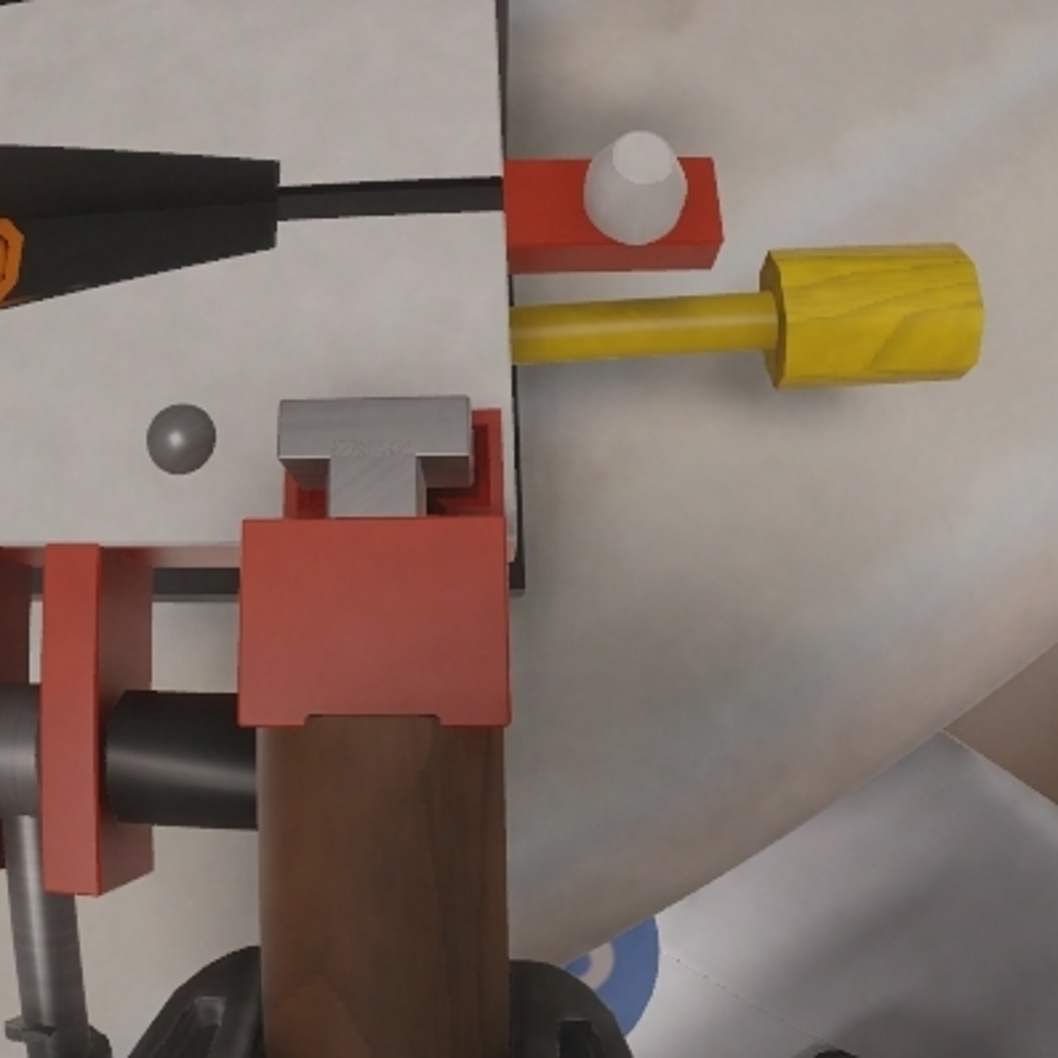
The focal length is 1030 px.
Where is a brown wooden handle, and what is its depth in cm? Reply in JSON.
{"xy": [395, 870], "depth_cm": 6.8}
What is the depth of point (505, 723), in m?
0.072
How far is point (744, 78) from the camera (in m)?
0.219
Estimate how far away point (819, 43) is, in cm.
22.2
